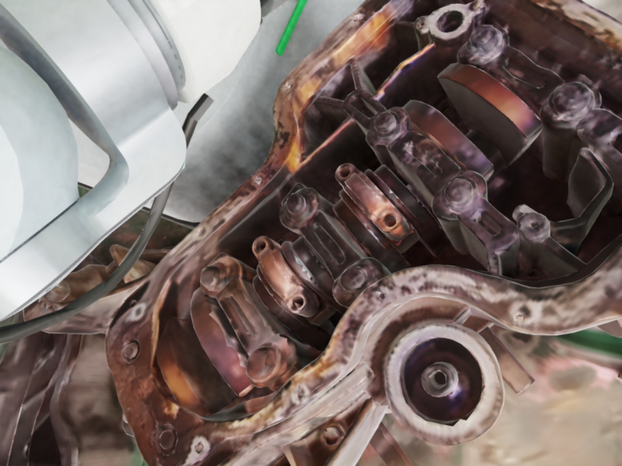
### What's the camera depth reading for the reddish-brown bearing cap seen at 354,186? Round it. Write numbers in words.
Thirty-two centimetres.

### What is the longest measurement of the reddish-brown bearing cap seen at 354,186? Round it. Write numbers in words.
Seven centimetres.

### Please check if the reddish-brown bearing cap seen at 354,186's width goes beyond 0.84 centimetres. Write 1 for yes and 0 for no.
1

